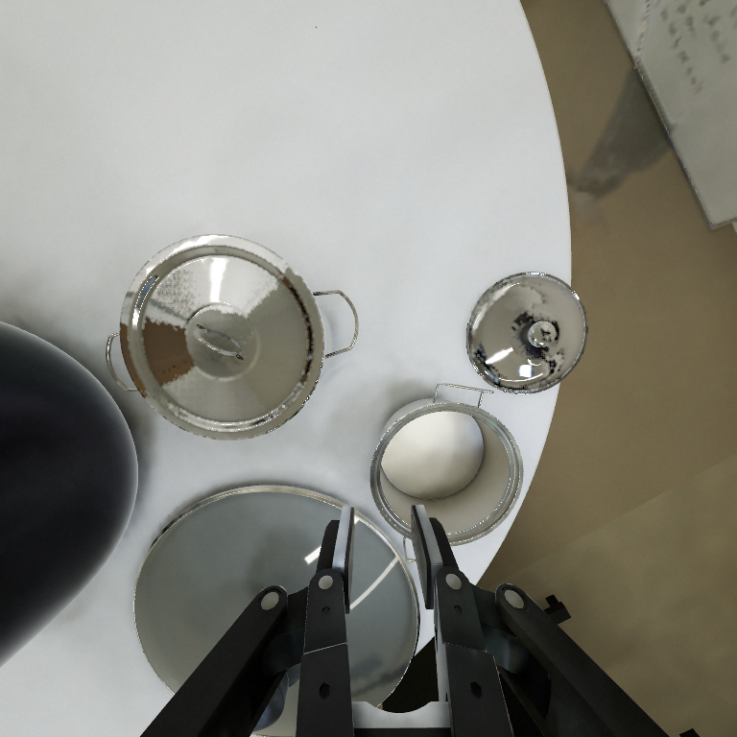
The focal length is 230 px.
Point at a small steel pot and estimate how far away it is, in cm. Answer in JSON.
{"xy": [420, 468], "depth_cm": 19.0}
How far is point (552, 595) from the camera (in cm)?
102.3
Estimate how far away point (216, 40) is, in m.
0.156
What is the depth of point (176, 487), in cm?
19.4
